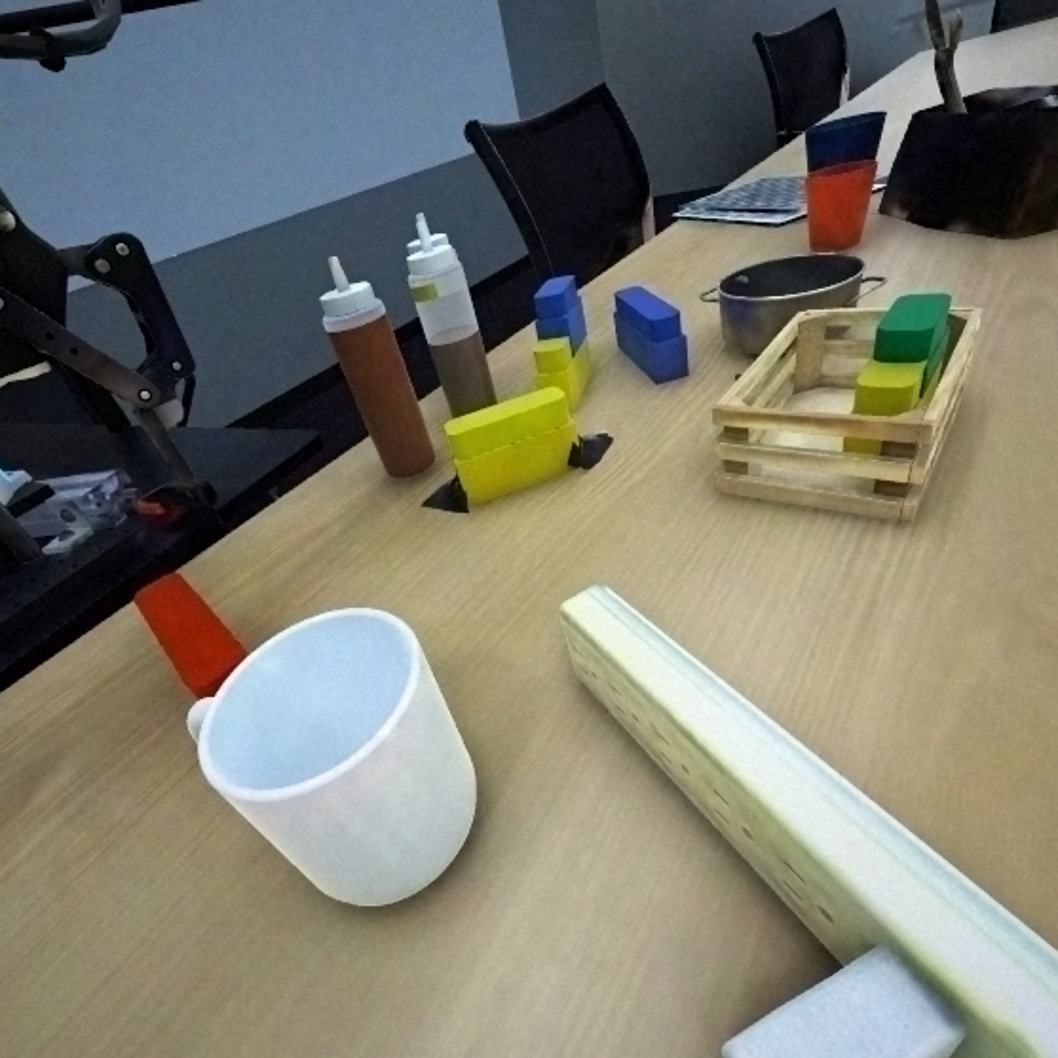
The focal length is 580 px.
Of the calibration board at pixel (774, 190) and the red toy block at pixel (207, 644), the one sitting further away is the calibration board.
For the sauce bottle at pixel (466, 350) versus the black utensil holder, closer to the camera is the sauce bottle.
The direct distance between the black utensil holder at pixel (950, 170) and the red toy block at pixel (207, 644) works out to 89.8 cm.
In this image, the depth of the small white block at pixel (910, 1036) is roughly 13.0 cm.
